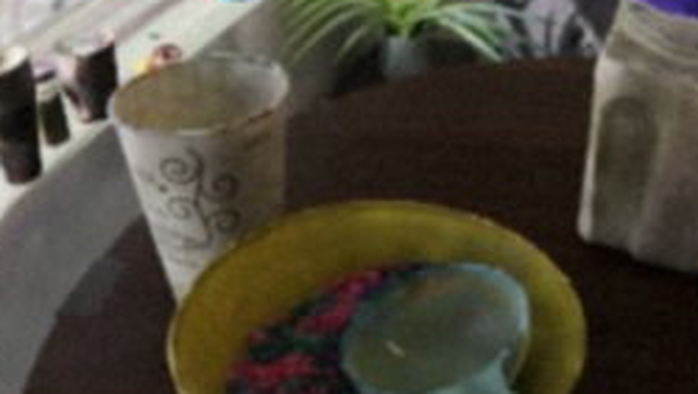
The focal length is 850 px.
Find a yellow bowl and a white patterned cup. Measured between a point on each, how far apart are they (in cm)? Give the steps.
Yellow bowl: at (266, 264), depth ≈ 41.2 cm
White patterned cup: at (182, 146), depth ≈ 37.3 cm
Offset across the image ≈ 6.1 cm
Depth offset = 41.2 - 37.3 = 3.9 cm
Straight-line distance = sqrt(offset across the image^2 + depth offset^2) = sqrt(6.1^2 + 3.9^2) = 7.2 cm
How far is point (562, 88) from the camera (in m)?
0.67
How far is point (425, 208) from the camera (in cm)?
41.8
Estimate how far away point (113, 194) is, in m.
1.10
